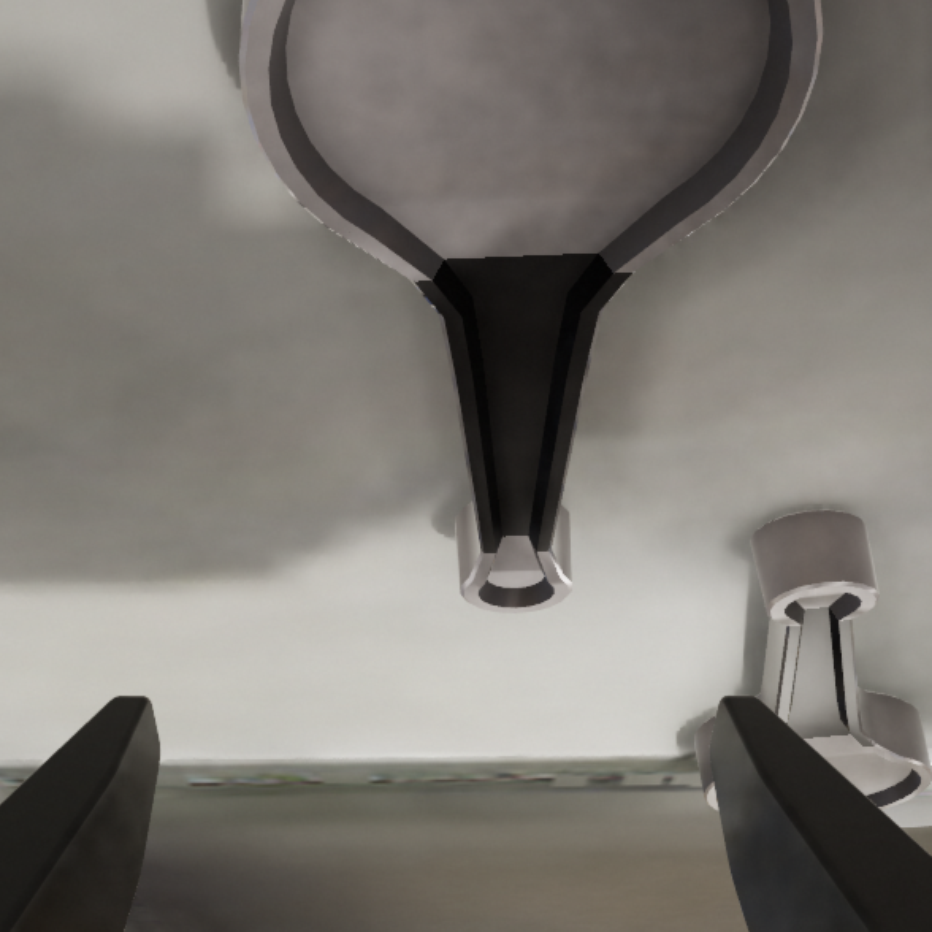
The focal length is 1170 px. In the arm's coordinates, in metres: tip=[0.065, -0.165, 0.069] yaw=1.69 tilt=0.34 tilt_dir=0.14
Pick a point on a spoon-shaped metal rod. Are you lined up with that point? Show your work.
Spoon-shaped metal rod: at (538, 181)
Spot straight below the gripper: (431, 327)
Offset right in the picture ≈ 0.011 m
Offset up in the picture ≈ 0.040 m
Picture right, in the arm's axes = (cos(yaw), sin(yaw)) = (cos(1.69), sin(1.69)) = (-0.119, 0.993)
Picture up, in the arm's axes = (-sin(yaw), cos(yaw)) = (-0.993, -0.119)
Move = offset right * picture right + offset up * picture up = 0.011 * (-0.119, 0.993) + 0.040 * (-0.993, -0.119) = (-0.041, 0.006) m
Goal = tip + move = (0.065, -0.165) + (-0.041, 0.006) = (0.024, -0.159) m
Length of the move = sqrt((-0.041)^2 + 0.006^2) = 0.041 m
Lined up (within 0.02 m)? 0.041 >= 0.02, so no
